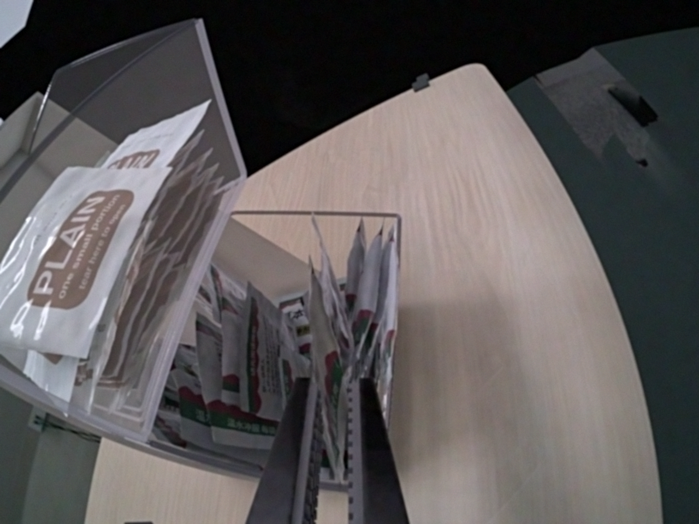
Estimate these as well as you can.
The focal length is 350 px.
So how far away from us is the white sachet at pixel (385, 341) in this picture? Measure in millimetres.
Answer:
123 mm
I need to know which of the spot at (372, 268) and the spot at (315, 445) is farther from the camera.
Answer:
the spot at (372, 268)
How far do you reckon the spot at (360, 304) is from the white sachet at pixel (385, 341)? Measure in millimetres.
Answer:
18 mm
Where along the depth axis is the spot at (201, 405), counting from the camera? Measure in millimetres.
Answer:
143 mm
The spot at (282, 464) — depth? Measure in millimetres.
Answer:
68 mm
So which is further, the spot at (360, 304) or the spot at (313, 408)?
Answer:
the spot at (360, 304)
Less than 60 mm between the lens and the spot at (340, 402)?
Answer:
no
